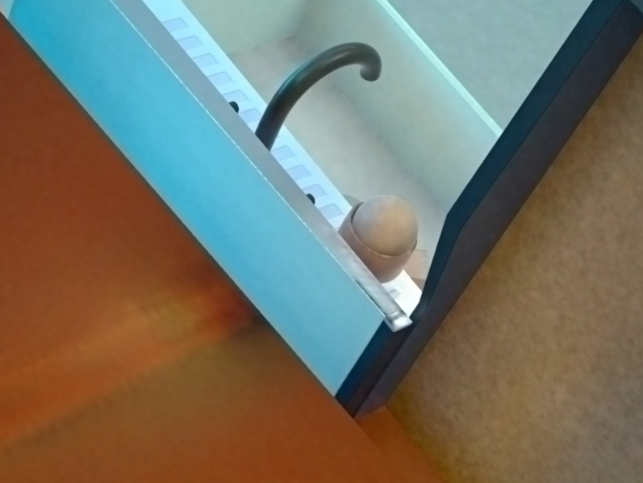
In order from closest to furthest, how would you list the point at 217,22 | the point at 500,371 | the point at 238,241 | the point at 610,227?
the point at 610,227
the point at 500,371
the point at 238,241
the point at 217,22

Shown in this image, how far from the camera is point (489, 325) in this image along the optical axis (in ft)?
3.164

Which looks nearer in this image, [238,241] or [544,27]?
[238,241]

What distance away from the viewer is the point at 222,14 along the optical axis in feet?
4.252

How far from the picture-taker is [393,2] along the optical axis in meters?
2.229

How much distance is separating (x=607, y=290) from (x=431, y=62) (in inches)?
16.96

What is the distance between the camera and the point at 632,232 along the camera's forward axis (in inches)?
34.23

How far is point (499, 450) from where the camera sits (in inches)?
38.83

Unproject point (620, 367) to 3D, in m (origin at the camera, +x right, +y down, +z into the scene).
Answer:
(0.155, 0.065, 0.901)

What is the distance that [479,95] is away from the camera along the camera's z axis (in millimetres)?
2170

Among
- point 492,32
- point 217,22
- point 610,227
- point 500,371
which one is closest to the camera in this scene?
point 610,227

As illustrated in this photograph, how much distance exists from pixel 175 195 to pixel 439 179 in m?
0.311

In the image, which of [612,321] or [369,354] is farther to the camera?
[369,354]

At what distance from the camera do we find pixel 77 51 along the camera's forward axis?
1.091 meters

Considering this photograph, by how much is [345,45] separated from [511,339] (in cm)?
23.1

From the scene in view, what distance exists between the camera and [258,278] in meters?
1.029

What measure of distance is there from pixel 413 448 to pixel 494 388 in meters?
0.085

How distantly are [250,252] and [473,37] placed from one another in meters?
1.268

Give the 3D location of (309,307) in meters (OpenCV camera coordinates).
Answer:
(-0.007, 0.038, 1.004)

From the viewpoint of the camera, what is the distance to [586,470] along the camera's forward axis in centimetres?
94.0

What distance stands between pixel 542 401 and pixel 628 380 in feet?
0.215

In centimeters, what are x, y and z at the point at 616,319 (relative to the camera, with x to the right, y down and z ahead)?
(15.2, 4.0, 89.4)

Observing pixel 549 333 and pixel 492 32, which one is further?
pixel 492 32
